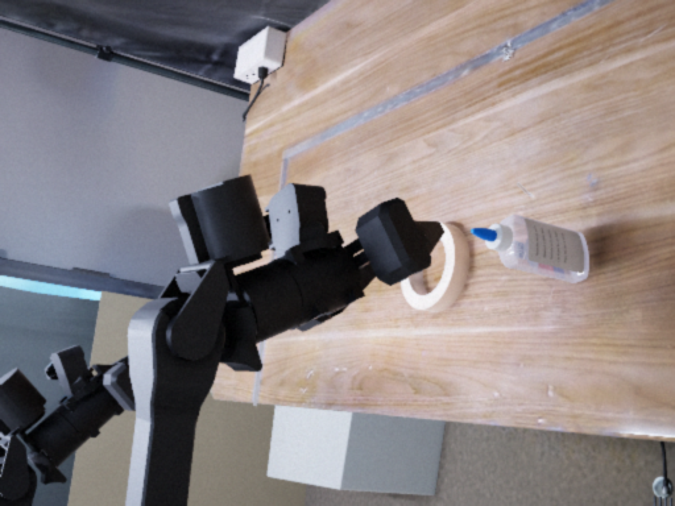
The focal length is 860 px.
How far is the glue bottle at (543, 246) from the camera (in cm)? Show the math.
Physical span ≈ 5.5 cm
Edge pixels: (538, 273), (549, 224)
Span in pixels = sqrt((549 - 538)^2 + (273 - 224)^2) = 50 px
Depth = focal length * physical span / span in pixels = 860 * 5.5 / 50 = 94.6 cm
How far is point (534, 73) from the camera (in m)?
1.04
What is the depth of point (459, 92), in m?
1.17
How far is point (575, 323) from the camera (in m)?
0.91
